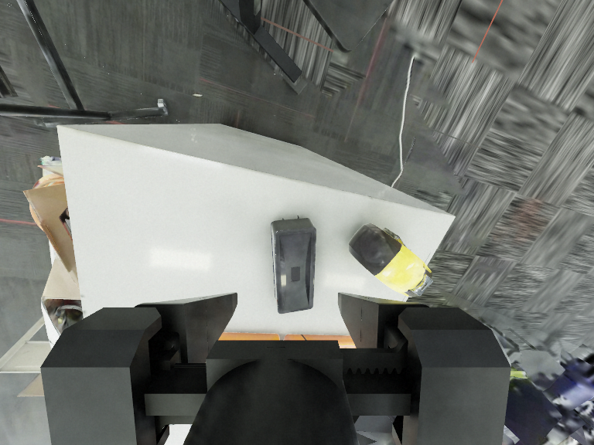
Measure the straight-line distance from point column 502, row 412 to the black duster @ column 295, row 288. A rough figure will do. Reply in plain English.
The distance is about 20 cm.

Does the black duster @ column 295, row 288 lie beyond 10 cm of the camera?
Yes.

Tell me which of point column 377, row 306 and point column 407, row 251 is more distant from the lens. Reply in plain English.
It's point column 407, row 251.

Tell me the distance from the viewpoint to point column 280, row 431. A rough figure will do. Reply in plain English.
I'd say 5 cm.

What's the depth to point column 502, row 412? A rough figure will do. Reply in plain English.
Estimated at 8 cm.

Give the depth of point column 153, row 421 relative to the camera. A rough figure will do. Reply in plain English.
I'd estimate 9 cm.

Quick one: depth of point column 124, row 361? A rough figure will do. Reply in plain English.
8 cm, roughly.

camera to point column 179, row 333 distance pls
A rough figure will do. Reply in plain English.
It's 11 cm away.

